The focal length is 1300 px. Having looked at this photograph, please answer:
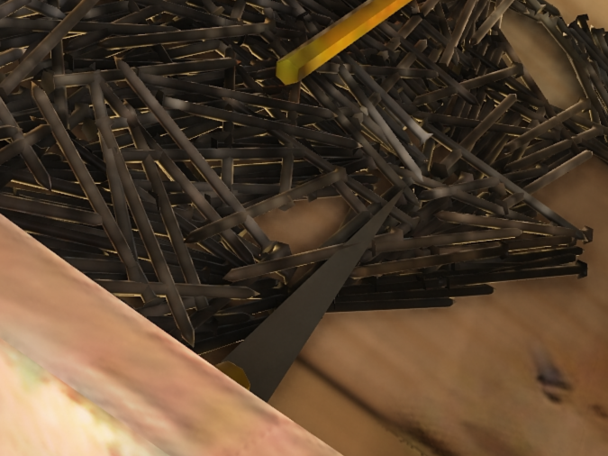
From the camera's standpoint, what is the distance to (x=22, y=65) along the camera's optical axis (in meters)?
0.245

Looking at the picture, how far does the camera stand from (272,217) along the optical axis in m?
0.265

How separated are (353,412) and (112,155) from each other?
2.60 inches

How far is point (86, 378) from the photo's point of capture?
120 millimetres

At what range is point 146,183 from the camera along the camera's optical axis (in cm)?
24.6

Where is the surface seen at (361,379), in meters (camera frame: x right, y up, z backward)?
(0.011, -0.029, -0.251)

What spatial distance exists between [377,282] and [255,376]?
0.149 feet

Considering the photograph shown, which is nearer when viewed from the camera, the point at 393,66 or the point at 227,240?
the point at 227,240

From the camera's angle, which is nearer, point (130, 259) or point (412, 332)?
point (130, 259)

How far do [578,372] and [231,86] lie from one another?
0.326ft

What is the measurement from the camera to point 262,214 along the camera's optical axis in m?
0.264

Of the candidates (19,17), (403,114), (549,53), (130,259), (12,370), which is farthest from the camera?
(549,53)

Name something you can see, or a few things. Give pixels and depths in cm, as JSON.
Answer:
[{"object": "yellow scissors", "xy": [282, 343], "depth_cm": 23.7}, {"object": "yellow pencil", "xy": [313, 51], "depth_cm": 28.6}]

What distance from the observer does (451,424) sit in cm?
25.7

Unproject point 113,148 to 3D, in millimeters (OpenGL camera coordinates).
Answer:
(-35, 15, -244)

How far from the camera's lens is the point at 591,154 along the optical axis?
1.101 feet

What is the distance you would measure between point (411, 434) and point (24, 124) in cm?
9.3

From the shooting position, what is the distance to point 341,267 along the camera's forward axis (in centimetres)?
25.8
